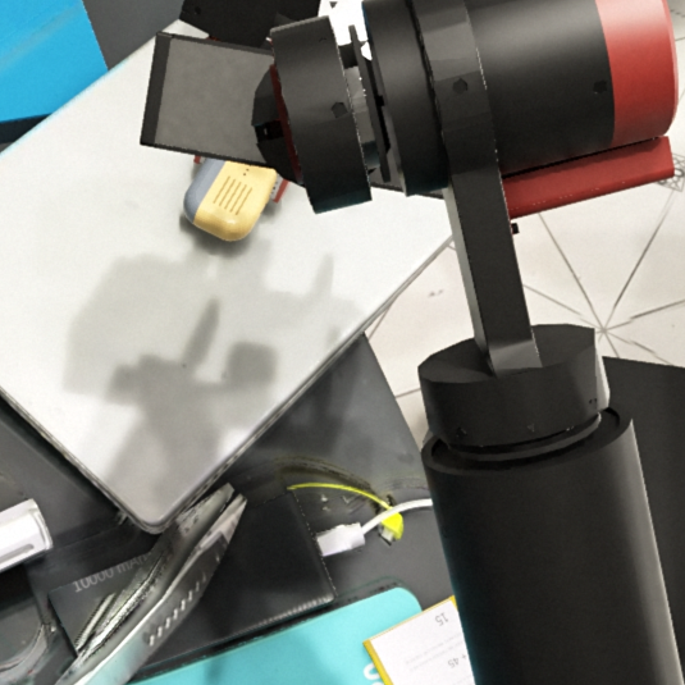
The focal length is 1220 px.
Next, the distance between the black power bank seen at <277, 547> and the spot at <620, 242>.
=> 130.7 cm
Depth reading at the black power bank seen at <277, 547>?
=> 72.8 cm
How far is the spot at <626, 552> from me, looking through this camera?
=> 33.4 cm
